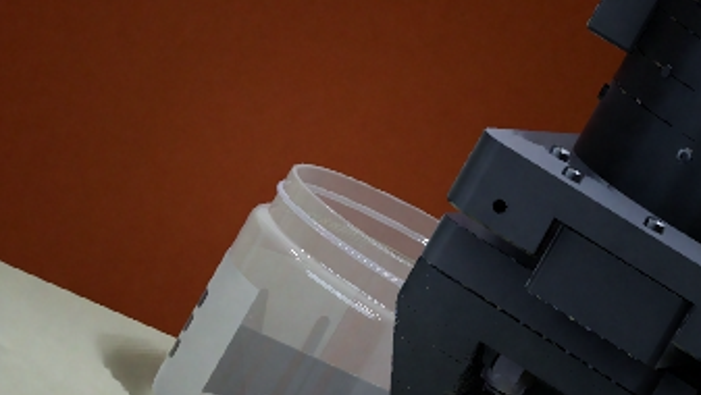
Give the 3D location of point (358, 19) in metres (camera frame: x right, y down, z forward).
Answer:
(0.003, -0.062, 1.746)

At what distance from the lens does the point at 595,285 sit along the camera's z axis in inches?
32.09

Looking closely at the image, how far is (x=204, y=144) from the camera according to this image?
1797 mm

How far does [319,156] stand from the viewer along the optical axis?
1734mm

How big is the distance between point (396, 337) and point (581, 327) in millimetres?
33

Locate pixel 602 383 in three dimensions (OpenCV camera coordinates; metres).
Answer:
(0.041, 0.030, 0.823)

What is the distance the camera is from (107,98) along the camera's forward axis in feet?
6.12

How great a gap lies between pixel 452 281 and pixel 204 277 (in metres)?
0.94

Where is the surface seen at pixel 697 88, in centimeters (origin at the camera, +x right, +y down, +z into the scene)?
(5.7, -1.8, 83.3)

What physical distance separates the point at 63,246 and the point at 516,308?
1.03 m

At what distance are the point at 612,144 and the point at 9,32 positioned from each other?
1.11 meters

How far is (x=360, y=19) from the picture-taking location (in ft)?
5.73

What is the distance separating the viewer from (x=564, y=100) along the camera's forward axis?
1.63 m

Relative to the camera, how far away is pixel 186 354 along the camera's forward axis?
4.121 ft

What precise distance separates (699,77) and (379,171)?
2.852ft

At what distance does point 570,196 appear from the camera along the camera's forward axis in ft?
2.67

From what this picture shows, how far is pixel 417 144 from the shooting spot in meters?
1.69

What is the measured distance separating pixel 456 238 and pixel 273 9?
3.171ft
